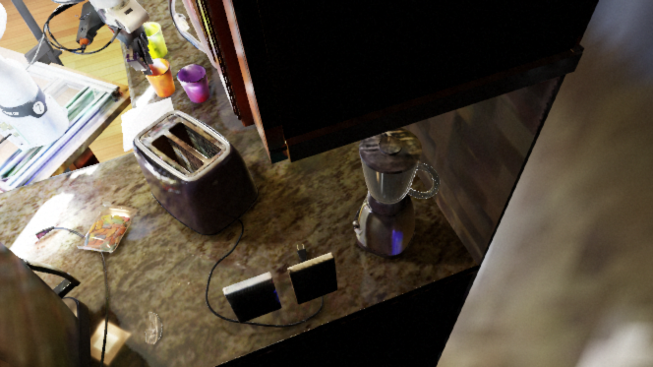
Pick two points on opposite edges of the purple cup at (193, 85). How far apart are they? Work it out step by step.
Real size ≈ 10.6 cm
Edge pixels: (190, 65), (196, 103)
Size in pixels = √((196 − 190)² + (103 − 65)²) = 38 px
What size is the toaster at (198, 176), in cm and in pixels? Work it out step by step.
Real size ≈ 28.7 cm
Edge pixels: (152, 122), (235, 221)
Size in pixels = √((235 − 152)² + (221 − 122)²) = 129 px
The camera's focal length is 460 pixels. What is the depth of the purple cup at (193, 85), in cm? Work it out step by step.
Depth = focal length × real size ÷ size in pixels = 460 × 10.6 ÷ 38 = 128.3 cm
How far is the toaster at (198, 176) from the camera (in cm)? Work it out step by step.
Depth = focal length × real size ÷ size in pixels = 460 × 28.7 ÷ 129 = 102.3 cm
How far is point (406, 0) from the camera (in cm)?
40.1
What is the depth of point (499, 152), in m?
0.745
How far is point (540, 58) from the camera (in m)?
0.523
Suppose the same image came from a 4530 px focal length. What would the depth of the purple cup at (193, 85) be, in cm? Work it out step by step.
Depth = focal length × real size ÷ size in pixels = 4530 × 10.6 ÷ 38 = 1263.6 cm
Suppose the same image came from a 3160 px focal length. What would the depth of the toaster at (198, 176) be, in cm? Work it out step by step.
Depth = focal length × real size ÷ size in pixels = 3160 × 28.7 ÷ 129 = 703.0 cm
